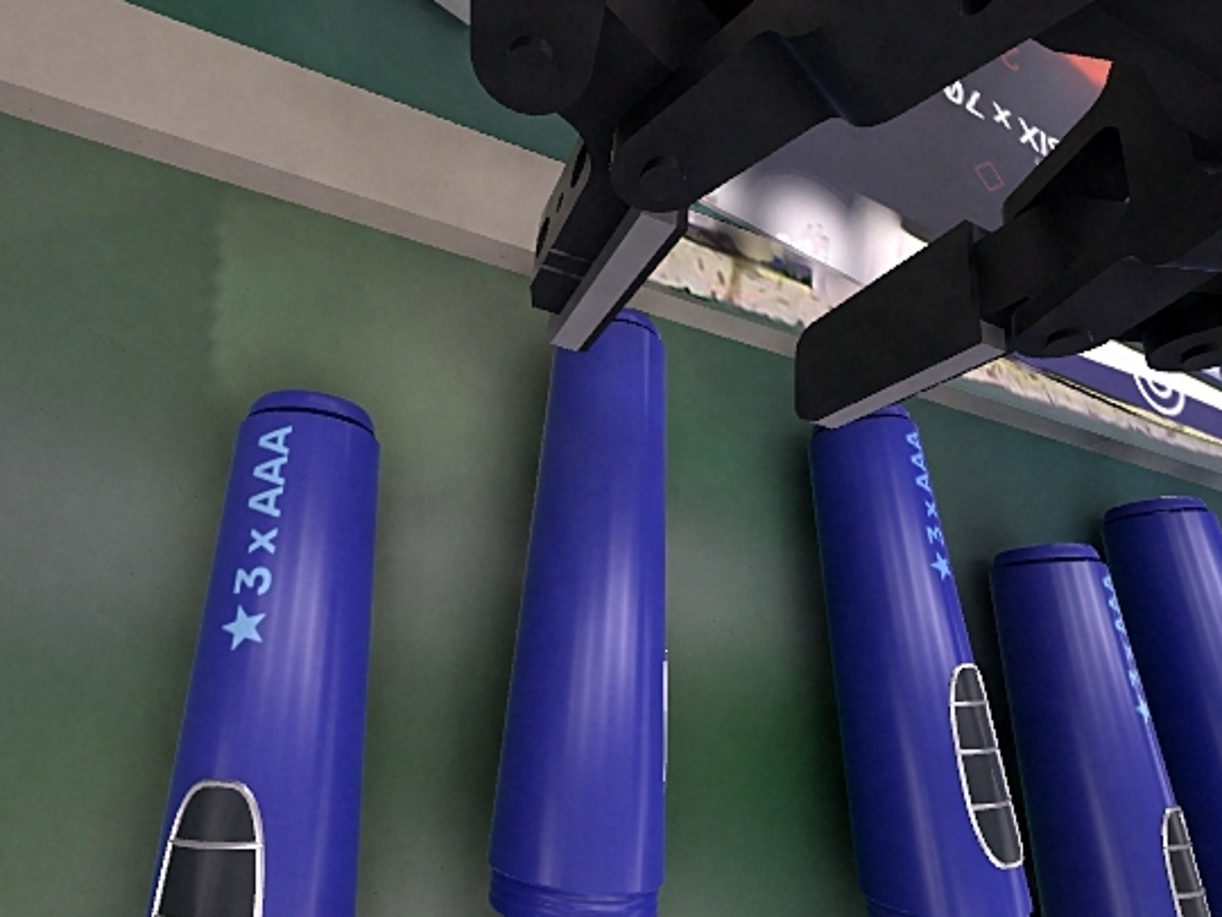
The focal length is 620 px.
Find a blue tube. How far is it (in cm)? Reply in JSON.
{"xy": [589, 893], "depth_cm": 12.3}
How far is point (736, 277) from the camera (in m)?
0.212
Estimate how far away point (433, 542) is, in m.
0.170
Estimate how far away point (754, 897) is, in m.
0.176
